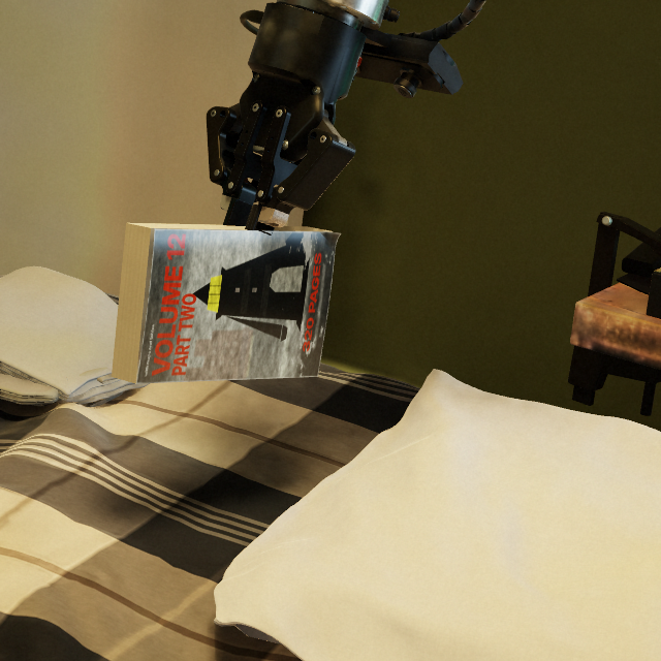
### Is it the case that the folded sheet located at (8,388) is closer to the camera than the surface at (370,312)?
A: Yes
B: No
A

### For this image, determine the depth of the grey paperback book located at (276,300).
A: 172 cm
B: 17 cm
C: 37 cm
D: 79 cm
A

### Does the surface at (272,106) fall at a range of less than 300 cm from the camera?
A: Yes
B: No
A

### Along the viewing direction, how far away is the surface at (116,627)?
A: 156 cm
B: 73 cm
A

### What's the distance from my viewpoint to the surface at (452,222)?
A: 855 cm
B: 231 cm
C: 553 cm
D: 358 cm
D

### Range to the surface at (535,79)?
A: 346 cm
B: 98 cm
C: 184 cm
A

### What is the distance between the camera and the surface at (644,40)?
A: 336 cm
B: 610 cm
A

